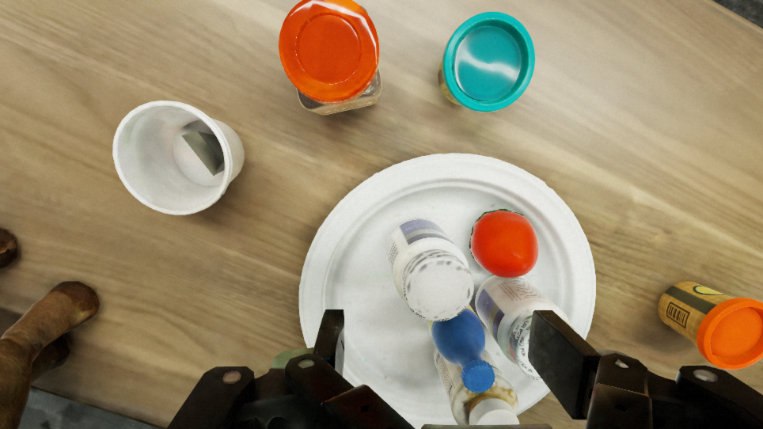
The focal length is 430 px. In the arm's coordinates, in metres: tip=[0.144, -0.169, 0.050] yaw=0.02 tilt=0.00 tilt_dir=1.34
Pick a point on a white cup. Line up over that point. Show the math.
White cup: pixel (140, 157)
Going straight down, the gripper lands at: (414, 271)
Error right in the image ≈ -0.159 m
Error up in the image ≈ 0.056 m
Image right, in the arm's axes = (cos(yaw), sin(yaw)) = (cos(0.02), sin(0.02)) = (1.000, 0.020)
Image up, in the arm's axes = (-sin(yaw), cos(yaw)) = (-0.020, 1.000)
Move = error right · image right + error up · image up = -0.159 · (1.000, 0.020) + 0.056 · (-0.020, 1.000) = (-0.160, 0.053) m
Goal = tip + move = (0.144, -0.169) + (-0.160, 0.053) = (-0.016, -0.116) m
Length of the move = √((-0.160)² + 0.053²) = 0.169 m
Already lined up (within 0.02 m)? 0.169 ≥ 0.02, so no
